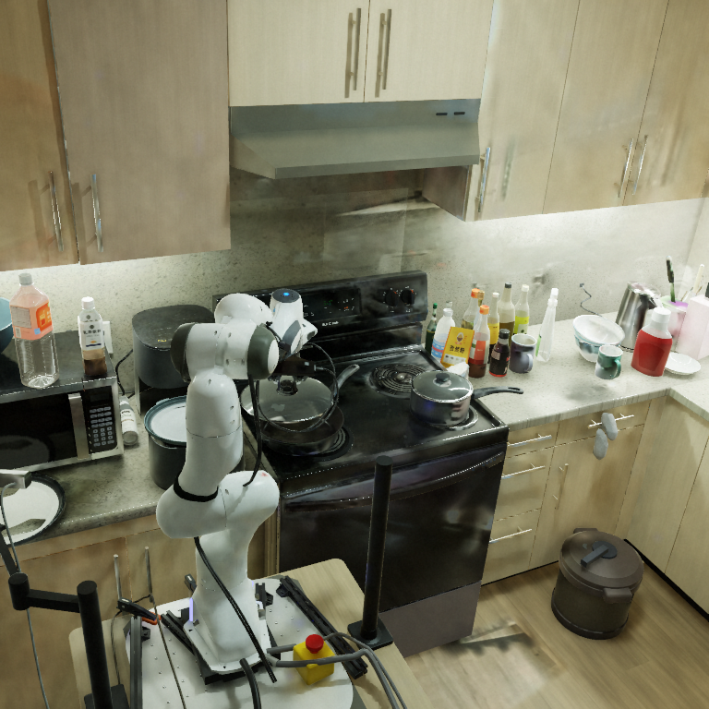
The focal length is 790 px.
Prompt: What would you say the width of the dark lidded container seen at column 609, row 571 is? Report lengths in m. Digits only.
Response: 0.28

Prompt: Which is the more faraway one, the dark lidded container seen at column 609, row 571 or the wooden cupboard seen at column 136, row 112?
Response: dark lidded container

